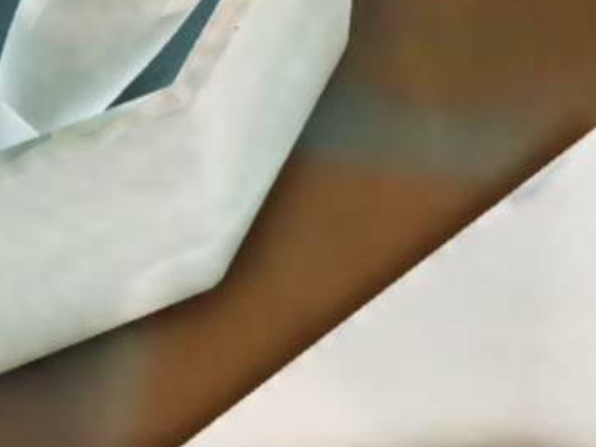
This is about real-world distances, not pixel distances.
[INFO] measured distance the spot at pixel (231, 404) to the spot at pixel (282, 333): 0.007 meters
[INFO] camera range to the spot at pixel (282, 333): 0.134 meters
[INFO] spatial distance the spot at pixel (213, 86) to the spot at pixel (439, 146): 0.045 meters
